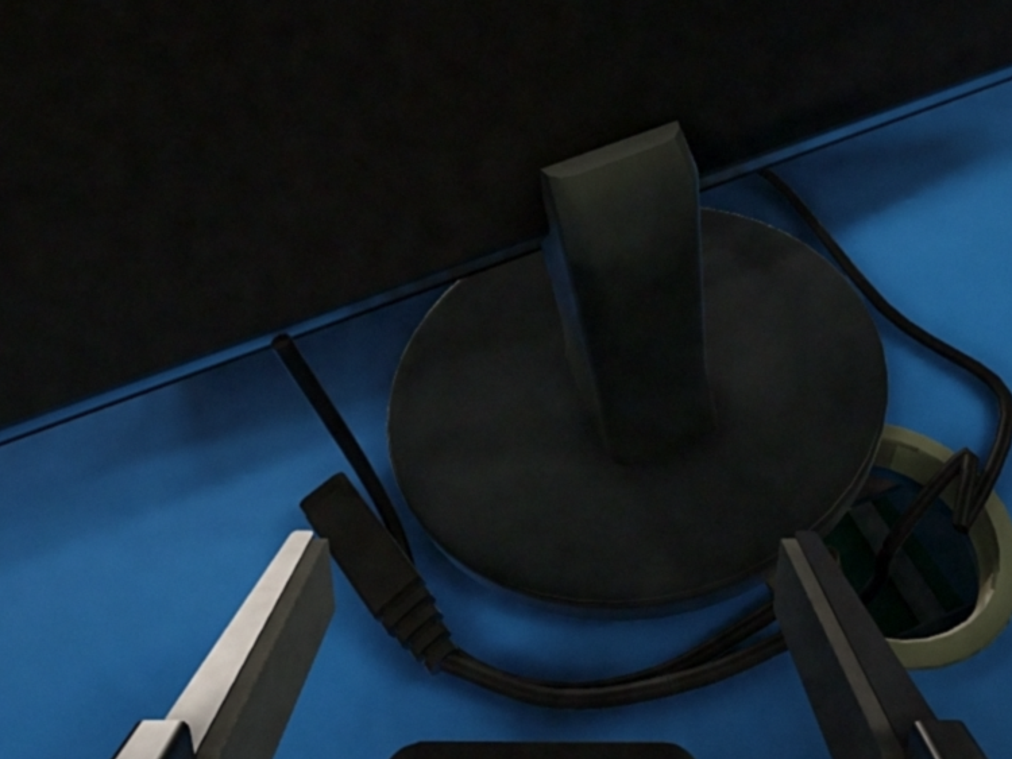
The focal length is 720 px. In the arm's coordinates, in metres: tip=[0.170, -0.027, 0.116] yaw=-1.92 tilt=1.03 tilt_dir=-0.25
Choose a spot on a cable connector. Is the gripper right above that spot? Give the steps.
Cable connector: at (369, 545)
Going straight down, the gripper lands at: (598, 665)
Gap right in the image ≈ -0.062 m
Gap up in the image ≈ 0.029 m
Image right, in the arm's axes = (cos(yaw), sin(yaw)) = (cos(-1.92), sin(-1.92)) = (-0.342, -0.940)
Image up, in the arm's axes = (-sin(yaw), cos(yaw)) = (0.940, -0.342)
Move = gap right × image right + gap up × image up = -0.062 × (-0.342, -0.940) + 0.029 × (0.940, -0.342) = (0.048, 0.048) m
Target = tip + move = (0.170, -0.027) + (0.048, 0.048) = (0.218, 0.021) m
Length of the move = √(0.048² + 0.048²) = 0.068 m
Lined up (within 0.02 m)? 0.068 ≥ 0.02, so no
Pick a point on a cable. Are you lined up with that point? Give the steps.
Cable: at (982, 486)
Going straight down, the gripper lands at: (598, 665)
Gap right in the image ≈ 0.112 m
Gap up in the image ≈ 0.040 m
Image right, in the arm's axes = (cos(yaw), sin(yaw)) = (cos(-1.92), sin(-1.92)) = (-0.342, -0.940)
Image up, in the arm's axes = (-sin(yaw), cos(yaw)) = (0.940, -0.342)
Move = gap right × image right + gap up × image up = 0.112 × (-0.342, -0.940) + 0.040 × (0.940, -0.342) = (-0.001, -0.119) m
Target = tip + move = (0.170, -0.027) + (-0.001, -0.119) = (0.169, -0.146) m
Length of the move = √((-0.001)² + (-0.119)²) = 0.119 m
Lined up (within 0.02 m)? 0.119 ≥ 0.02, so no
